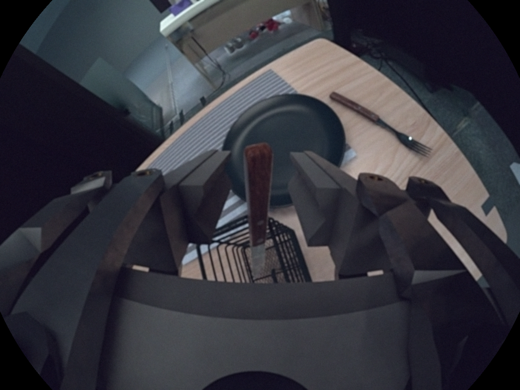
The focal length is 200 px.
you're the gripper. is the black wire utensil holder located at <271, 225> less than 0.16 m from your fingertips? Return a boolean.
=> True
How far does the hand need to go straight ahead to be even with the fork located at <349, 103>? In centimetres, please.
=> 22.0 cm
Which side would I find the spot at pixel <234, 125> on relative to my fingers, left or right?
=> Left
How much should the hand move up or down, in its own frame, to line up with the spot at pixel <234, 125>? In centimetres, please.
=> Up: 1.4 cm
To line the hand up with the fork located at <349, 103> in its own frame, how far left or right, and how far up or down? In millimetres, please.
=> Right: 151 mm and up: 62 mm
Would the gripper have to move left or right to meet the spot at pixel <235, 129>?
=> Left
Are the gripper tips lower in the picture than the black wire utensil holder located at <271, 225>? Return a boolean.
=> False
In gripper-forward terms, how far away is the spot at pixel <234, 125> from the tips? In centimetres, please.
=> 26.7 cm
